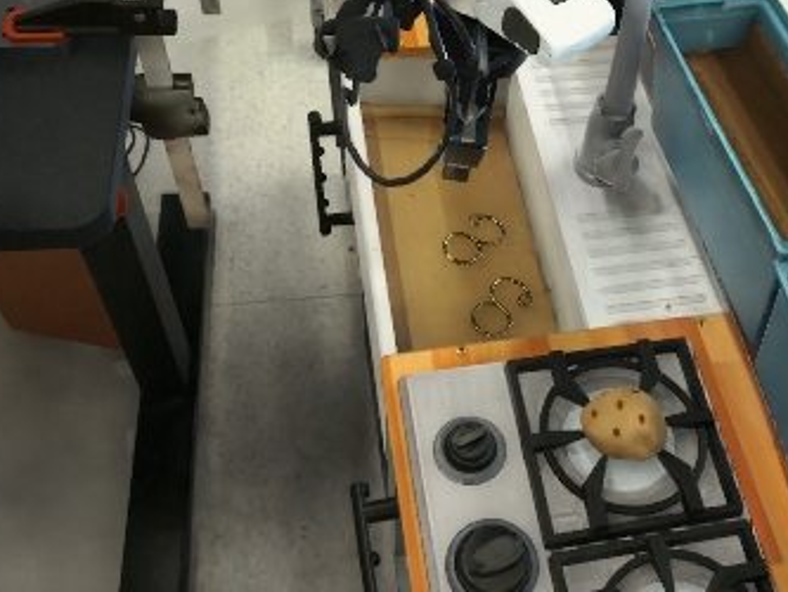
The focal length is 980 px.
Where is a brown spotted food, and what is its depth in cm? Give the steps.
Pixel: (642, 432)
Opposite edges: (587, 438), (662, 413)
Size in the image = √((662 - 587)² + (438 - 413)²) = 79 px
Physical size ≈ 5.3 cm
Distance from the camera = focal length · physical size / size in the image = 980 · 5.3 / 79 = 65.7 cm
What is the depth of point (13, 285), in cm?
124.3
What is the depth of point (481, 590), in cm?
60.6
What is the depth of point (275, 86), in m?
1.666
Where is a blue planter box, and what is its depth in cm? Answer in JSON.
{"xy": [699, 174], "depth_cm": 72.4}
